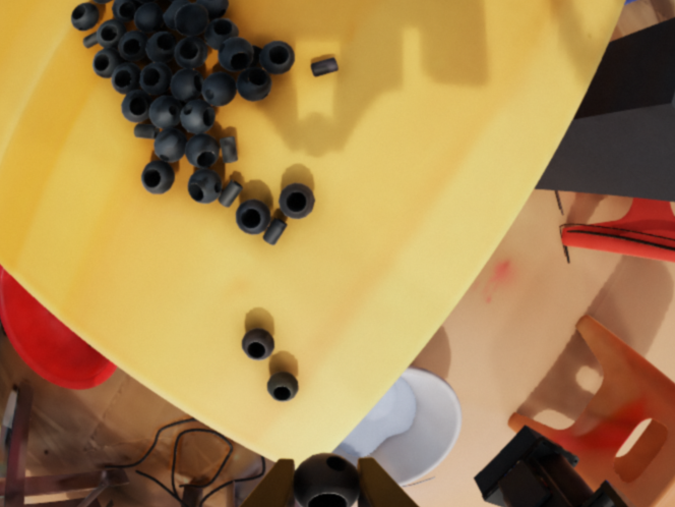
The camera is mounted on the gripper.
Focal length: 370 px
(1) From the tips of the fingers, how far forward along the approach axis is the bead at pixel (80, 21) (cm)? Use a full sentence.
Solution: The axial distance from the jaws to the bead at pixel (80, 21) is 9.5 cm.
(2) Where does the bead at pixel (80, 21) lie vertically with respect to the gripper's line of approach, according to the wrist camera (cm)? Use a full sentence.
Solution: Measured in the wrist cam image, the bead at pixel (80, 21)'s vertical distance from the end effector's aim line is 17.7 cm up.
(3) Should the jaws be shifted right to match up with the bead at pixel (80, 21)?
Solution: No.
